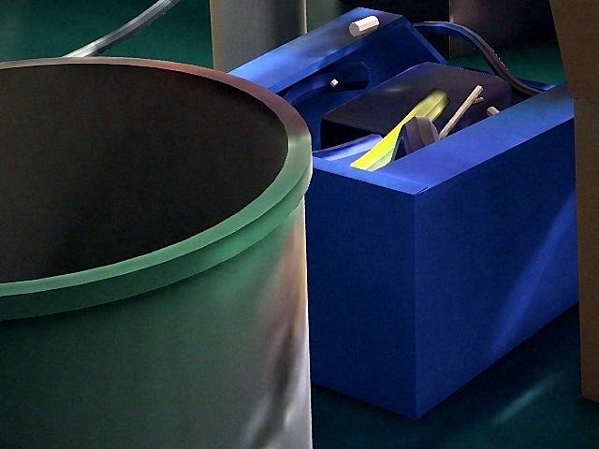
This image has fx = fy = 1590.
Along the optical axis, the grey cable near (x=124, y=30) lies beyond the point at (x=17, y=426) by 32.5 centimeters.
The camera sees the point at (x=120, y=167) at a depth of 41.0 centimeters.
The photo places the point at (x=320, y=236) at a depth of 42.4 centimeters.
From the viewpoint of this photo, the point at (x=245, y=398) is 33.0 centimeters away.
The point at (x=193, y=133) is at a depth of 39.6 centimeters.
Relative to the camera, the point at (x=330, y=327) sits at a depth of 43.6 centimeters.
